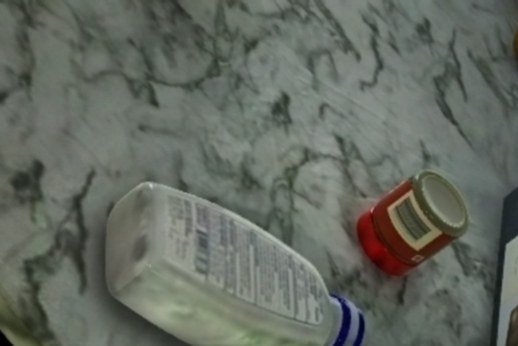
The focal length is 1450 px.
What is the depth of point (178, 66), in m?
0.81
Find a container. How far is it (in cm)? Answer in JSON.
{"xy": [411, 235], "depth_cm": 81.9}
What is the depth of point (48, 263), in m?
0.66
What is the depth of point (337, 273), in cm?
81.1
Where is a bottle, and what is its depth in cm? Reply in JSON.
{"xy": [192, 287], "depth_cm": 66.3}
